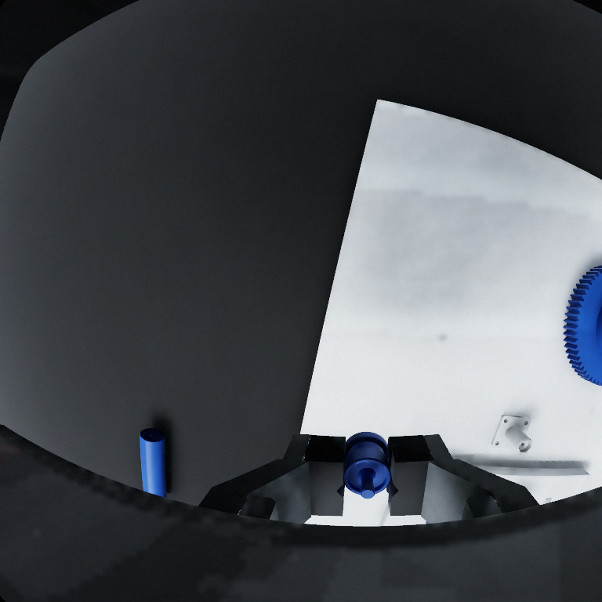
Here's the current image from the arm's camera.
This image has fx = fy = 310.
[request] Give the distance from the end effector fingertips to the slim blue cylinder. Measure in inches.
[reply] 5.3 inches
